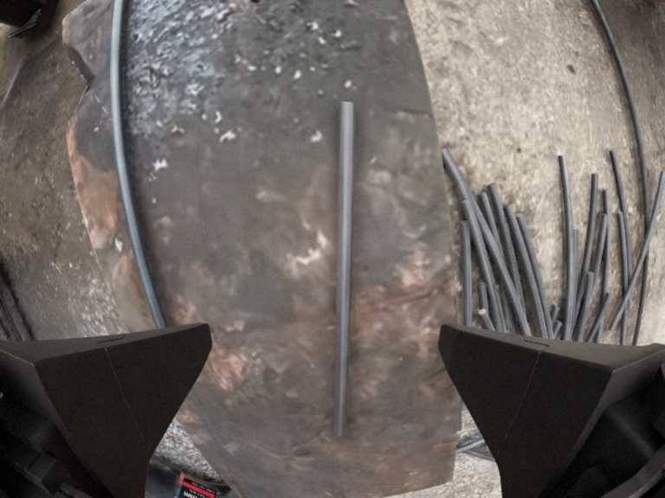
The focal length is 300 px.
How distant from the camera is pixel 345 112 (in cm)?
10.0

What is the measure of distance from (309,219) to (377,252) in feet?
0.10

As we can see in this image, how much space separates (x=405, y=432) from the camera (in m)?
0.14

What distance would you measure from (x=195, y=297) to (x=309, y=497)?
0.526 feet

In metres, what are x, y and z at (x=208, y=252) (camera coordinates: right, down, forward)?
(-0.051, 0.001, 0.118)

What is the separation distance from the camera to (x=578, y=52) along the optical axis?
0.14 m

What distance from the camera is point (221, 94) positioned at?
0.10 metres

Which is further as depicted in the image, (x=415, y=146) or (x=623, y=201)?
(x=623, y=201)

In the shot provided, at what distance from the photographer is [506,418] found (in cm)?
6.1

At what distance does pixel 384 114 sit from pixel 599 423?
11.4 cm

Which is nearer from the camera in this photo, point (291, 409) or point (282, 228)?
point (282, 228)

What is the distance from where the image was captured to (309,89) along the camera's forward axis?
10.3 cm

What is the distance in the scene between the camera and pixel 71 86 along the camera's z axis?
0.514 feet

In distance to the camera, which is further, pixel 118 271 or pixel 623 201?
pixel 623 201

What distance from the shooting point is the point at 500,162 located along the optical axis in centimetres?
16.6

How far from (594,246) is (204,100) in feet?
0.89

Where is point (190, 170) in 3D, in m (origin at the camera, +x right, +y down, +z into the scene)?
(-0.056, -0.031, 0.110)
